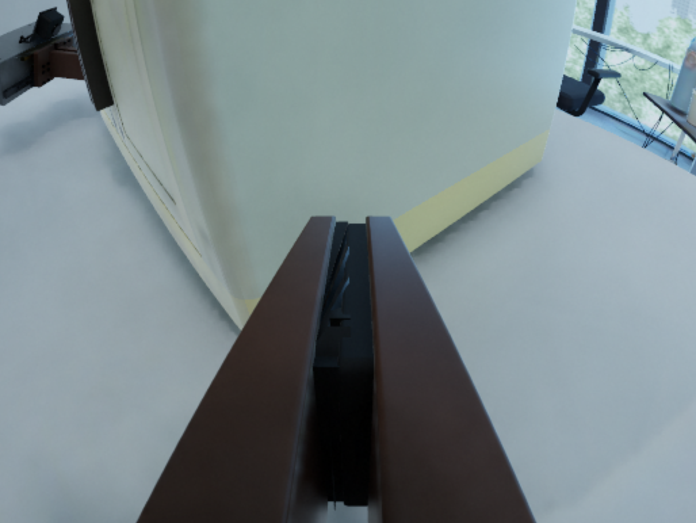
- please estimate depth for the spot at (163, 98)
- approx. 6.4 cm
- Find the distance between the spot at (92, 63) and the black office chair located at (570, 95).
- approx. 153.5 cm
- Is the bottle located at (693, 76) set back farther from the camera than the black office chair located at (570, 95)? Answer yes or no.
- no
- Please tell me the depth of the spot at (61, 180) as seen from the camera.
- approx. 21.3 cm
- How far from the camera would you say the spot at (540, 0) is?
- approx. 10.7 cm
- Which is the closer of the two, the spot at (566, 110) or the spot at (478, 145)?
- the spot at (478, 145)
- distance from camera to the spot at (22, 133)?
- approx. 31.2 cm
